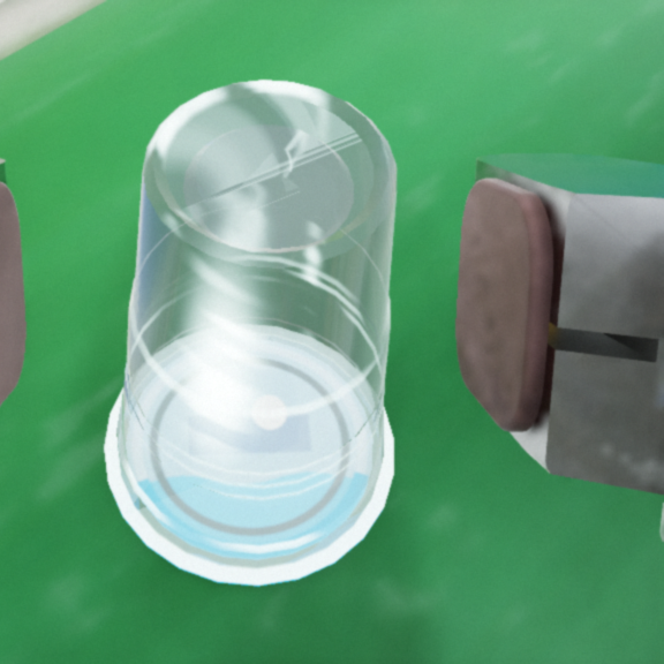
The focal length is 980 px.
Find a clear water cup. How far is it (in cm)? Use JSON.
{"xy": [286, 296], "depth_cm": 13.6}
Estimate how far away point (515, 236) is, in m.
0.116
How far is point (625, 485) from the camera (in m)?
0.111
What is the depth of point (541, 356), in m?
0.113
